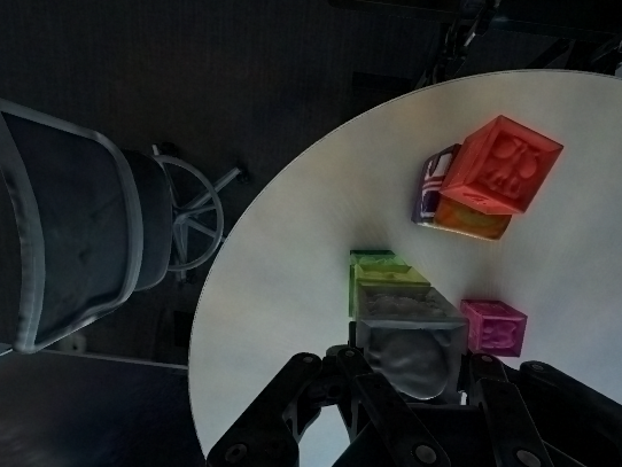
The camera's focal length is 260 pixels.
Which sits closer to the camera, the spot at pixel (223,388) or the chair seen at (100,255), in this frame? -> spot at pixel (223,388)
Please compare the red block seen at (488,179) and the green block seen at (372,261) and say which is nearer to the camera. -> red block
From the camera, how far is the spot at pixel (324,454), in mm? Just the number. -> 373
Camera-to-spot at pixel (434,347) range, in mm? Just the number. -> 115
